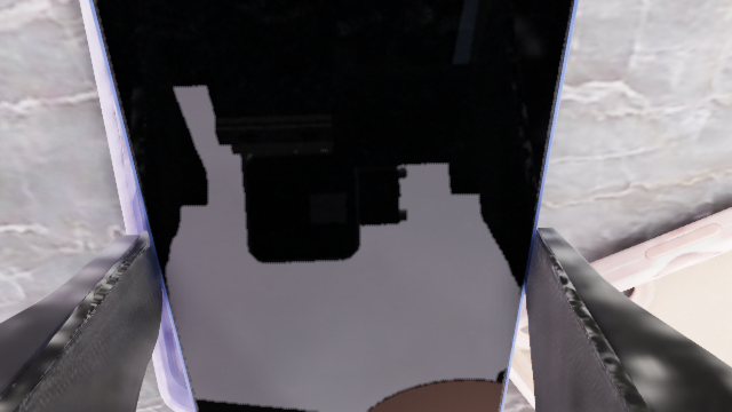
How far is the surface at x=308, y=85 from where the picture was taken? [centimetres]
12.5 centimetres.
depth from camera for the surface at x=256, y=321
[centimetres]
16.1 centimetres.
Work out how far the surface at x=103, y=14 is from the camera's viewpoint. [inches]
4.6 inches.
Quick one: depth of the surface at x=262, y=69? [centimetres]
12.3 centimetres.
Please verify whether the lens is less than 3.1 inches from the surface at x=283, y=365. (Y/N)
N.
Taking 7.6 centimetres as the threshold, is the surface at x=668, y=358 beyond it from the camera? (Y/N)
Y.
